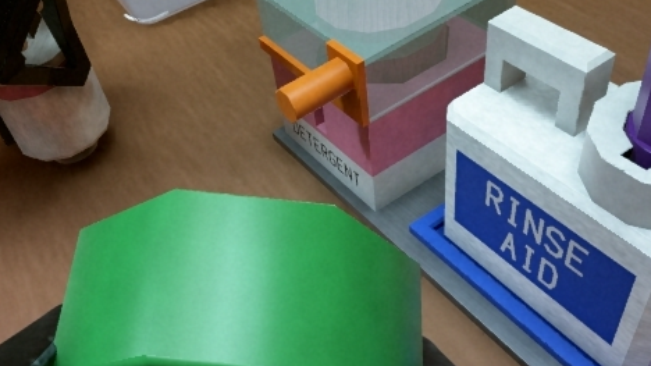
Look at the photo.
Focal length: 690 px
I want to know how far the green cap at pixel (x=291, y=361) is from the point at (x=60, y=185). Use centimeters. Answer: 37.3 cm.
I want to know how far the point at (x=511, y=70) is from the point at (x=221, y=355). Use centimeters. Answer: 23.5 cm.
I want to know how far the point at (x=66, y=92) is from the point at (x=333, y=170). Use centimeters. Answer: 15.5 cm.
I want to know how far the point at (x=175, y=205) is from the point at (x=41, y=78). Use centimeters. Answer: 29.5 cm.
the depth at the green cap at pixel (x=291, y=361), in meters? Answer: 0.071 m.
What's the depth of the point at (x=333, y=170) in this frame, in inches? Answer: 14.8 in.
